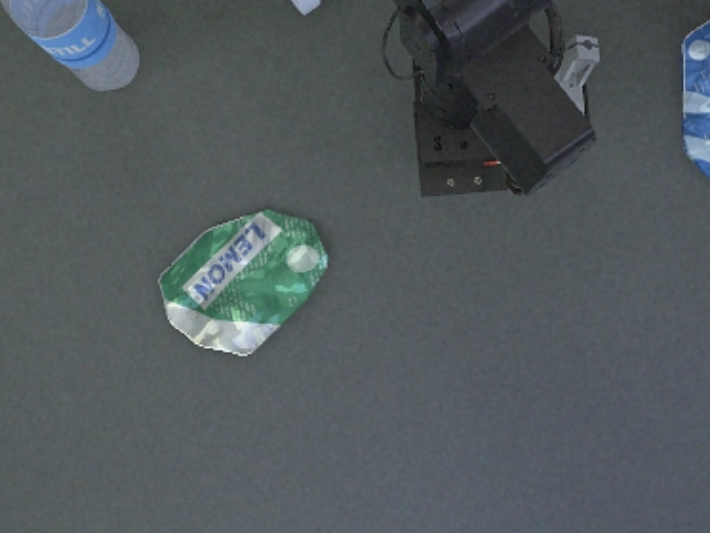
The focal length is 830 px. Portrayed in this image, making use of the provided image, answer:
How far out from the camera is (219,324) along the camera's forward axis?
71.3 centimetres

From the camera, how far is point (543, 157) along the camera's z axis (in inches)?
18.73

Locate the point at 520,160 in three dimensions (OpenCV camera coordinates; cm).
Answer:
(10.1, -6.5, 50.2)

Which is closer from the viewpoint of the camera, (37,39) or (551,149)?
(551,149)

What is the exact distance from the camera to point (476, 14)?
0.433 metres

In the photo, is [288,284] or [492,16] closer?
[492,16]

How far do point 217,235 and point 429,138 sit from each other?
0.724 ft

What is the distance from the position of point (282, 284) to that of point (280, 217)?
0.060 meters

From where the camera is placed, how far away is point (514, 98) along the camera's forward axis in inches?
18.95

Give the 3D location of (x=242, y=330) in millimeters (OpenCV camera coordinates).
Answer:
(-95, 54, 711)

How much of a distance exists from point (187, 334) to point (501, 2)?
0.411 metres

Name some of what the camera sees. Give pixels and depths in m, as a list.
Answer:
- flattened green can [265, 257]: 0.718 m
- clear bottle [75, 12]: 0.647 m

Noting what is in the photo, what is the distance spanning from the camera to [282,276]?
2.335 feet

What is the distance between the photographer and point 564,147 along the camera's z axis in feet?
1.562

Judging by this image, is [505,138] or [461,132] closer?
[505,138]

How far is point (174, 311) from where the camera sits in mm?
722

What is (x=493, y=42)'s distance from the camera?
45.2cm

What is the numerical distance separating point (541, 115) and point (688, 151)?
0.281 meters
